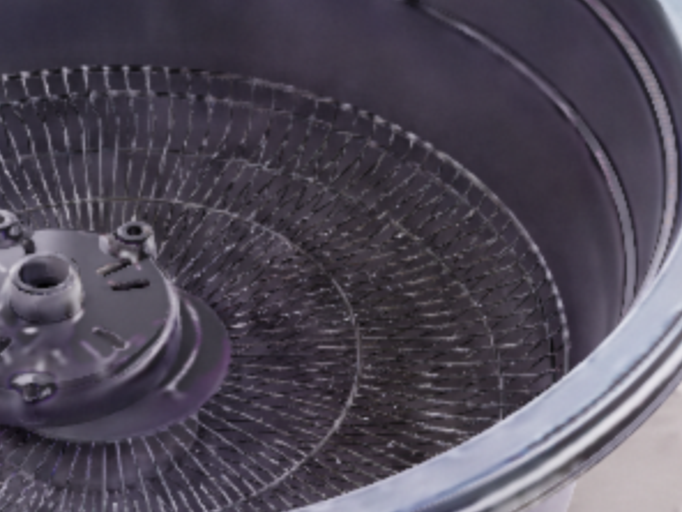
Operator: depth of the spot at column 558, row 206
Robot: 1.42 metres
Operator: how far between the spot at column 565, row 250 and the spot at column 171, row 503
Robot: 0.24 metres
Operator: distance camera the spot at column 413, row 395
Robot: 1.41 metres
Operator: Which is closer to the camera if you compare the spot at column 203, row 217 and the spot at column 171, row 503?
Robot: the spot at column 171, row 503
